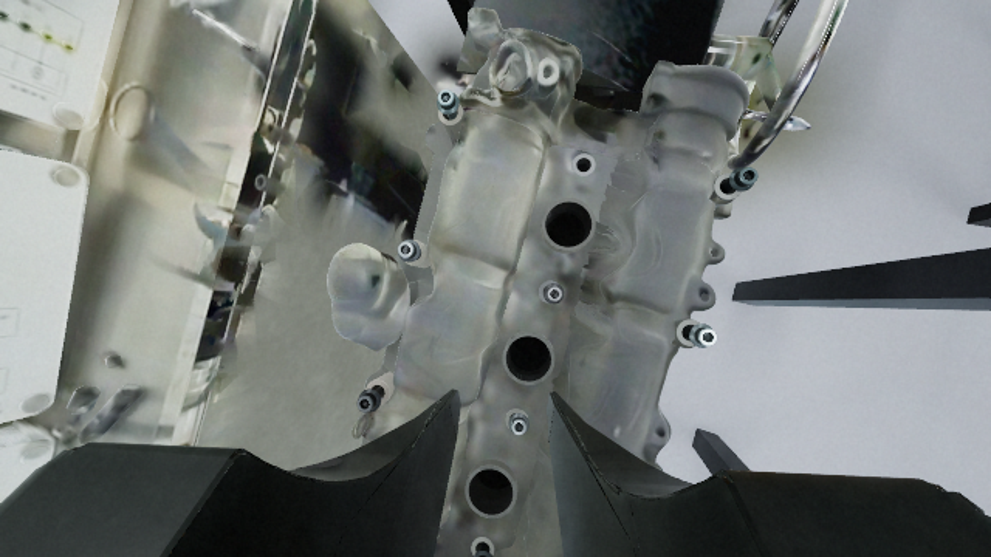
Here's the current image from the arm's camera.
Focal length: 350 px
For alignment with the dark grey bolt at (x=740, y=180), is a rightward move of the end effector required? Yes
I need to center on the surface at (x=530, y=8). Shift left or right? Reply in plain English. For alignment with the surface at (x=530, y=8), the direction of travel is right.
Quick sanity check: is the surface at (x=542, y=345) closer than 6 centimetres to the end effector tips? No
Report fingertip-to-surface at (x=795, y=98) range. I need it in centimetres. Reply in plain English. The gap from the gripper tips to the surface at (x=795, y=98) is around 29.5 centimetres.
Robot self-check: advance 5 centimetres in gripper direction; still short of the dark grey bolt at (x=740, y=180)? Yes
How far back from the lens is the surface at (x=530, y=8), in centimetres? Reply in plain English. Seen from the camera, the surface at (x=530, y=8) lies at a depth of 31.9 centimetres.
